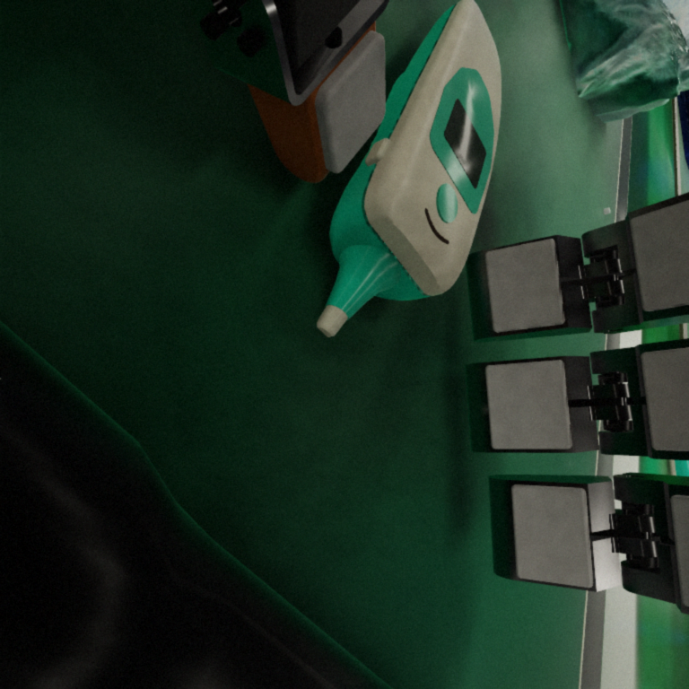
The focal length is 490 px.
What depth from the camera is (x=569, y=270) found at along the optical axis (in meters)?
0.150

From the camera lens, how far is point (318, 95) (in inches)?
3.92

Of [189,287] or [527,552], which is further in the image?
[527,552]

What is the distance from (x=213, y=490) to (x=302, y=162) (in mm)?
79

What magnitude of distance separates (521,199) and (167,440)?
0.234 meters

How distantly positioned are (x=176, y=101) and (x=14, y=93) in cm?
3.2

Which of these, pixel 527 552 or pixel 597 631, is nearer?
pixel 527 552

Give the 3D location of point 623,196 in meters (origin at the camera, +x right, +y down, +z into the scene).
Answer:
(0.279, -0.147, 0.491)

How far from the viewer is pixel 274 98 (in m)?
0.105

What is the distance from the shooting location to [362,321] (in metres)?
0.147

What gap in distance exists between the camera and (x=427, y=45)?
16.1 cm

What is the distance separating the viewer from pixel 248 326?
0.375 ft

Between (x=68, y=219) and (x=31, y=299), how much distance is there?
0.016 m

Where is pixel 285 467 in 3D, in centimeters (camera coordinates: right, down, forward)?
(-1.4, 2.9, 11.7)

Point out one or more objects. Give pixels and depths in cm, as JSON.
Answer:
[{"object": "teal thermometer housing", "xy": [352, 283], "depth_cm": 13.1}]

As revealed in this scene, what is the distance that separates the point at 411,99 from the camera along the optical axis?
13.7 centimetres

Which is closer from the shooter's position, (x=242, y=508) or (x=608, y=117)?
(x=242, y=508)

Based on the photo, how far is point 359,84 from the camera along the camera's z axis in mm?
106
